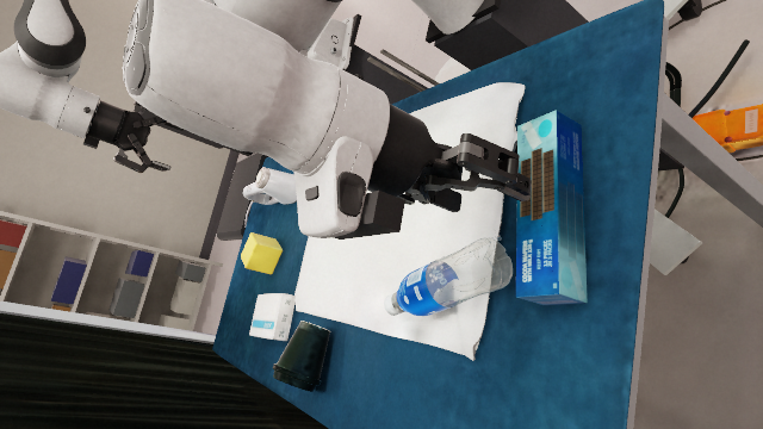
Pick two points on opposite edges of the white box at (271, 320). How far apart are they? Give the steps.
True size ≈ 9.6 cm
Endpoints: (268, 338), (277, 293)
Size in the image = √((277 - 268)² + (338 - 293)²) = 46 px
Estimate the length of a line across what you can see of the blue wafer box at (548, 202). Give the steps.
True size ≈ 21.2 cm
Endpoints: (545, 114), (552, 305)
Size in the image = √((552 - 545)² + (305 - 114)²) = 191 px
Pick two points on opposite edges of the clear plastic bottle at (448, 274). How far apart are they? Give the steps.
True size ≈ 5.9 cm
Endpoints: (440, 258), (462, 301)
Size in the image = √((462 - 440)² + (301 - 258)²) = 48 px
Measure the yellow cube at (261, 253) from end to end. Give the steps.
True size ≈ 9.4 cm
Endpoints: (256, 271), (266, 236)
Size in the image = √((266 - 256)² + (271 - 236)²) = 36 px
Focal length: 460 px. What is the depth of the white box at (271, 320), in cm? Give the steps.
Distance from the camera = focal length × true size / size in the image = 460 × 9.6 / 46 = 96.0 cm
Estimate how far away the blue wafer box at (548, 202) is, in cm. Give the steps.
Distance from the camera = focal length × true size / size in the image = 460 × 21.2 / 191 = 51.1 cm
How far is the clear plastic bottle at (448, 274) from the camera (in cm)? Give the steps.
Distance from the camera = focal length × true size / size in the image = 460 × 5.9 / 48 = 56.5 cm
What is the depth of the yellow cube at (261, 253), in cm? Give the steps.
Distance from the camera = focal length × true size / size in the image = 460 × 9.4 / 36 = 120.1 cm
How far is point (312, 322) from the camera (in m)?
0.919
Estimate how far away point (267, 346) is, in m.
1.055
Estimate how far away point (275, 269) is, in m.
1.145
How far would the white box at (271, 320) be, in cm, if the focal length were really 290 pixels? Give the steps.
Distance from the camera = focal length × true size / size in the image = 290 × 9.6 / 46 = 60.5 cm
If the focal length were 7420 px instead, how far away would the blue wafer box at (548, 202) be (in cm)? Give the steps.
Distance from the camera = focal length × true size / size in the image = 7420 × 21.2 / 191 = 823.6 cm
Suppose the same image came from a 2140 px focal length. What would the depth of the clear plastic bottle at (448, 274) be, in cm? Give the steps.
Distance from the camera = focal length × true size / size in the image = 2140 × 5.9 / 48 = 263.0 cm
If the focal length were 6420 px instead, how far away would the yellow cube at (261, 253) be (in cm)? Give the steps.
Distance from the camera = focal length × true size / size in the image = 6420 × 9.4 / 36 = 1676.3 cm
